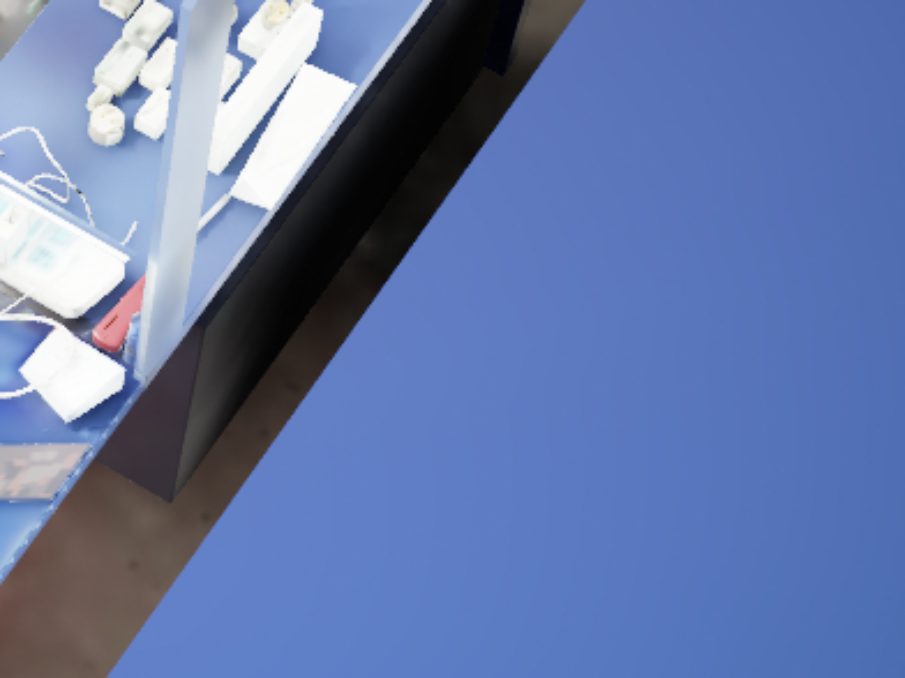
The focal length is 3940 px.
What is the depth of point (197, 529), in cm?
540.6
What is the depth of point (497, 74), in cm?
585.8
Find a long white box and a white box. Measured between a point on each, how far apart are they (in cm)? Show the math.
Long white box: at (264, 81), depth ≈ 479.1 cm
White box: at (98, 381), depth ≈ 459.0 cm
Difference in the image plane ≈ 41.2 cm
Depth difference = 479.1 - 459.0 = 20.1 cm
Total distance = √(difference in the image plane² + depth difference²) = √(41.2² + 20.1²) = 45.8 cm
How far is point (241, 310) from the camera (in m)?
5.17
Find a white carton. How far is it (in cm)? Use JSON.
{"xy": [273, 151], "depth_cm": 474.2}
